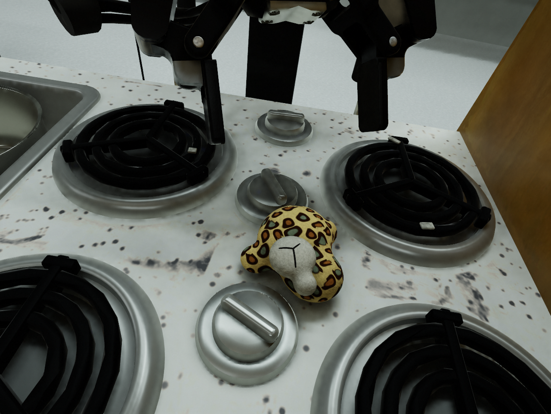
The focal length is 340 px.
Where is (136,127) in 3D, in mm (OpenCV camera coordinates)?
(-109, -62, 263)

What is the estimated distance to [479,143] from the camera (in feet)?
1.000

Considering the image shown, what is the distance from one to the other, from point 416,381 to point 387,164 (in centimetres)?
15.5

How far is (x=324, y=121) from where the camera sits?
326mm

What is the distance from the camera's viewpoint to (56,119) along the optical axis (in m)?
0.329

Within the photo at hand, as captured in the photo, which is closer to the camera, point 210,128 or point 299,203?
point 210,128

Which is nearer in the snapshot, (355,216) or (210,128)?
(210,128)

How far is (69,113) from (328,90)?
5.084 feet

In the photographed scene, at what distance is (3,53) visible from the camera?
1500 millimetres

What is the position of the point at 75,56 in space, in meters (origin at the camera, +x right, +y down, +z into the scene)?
(-0.938, -0.702, 1.569)

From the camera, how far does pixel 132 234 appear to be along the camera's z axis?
0.207 metres

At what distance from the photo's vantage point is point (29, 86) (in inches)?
12.24

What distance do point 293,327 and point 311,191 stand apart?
0.364ft

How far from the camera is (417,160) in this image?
0.274 meters

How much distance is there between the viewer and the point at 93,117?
0.891 ft

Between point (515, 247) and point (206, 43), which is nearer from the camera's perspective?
point (206, 43)

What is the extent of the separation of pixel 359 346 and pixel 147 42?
0.562ft
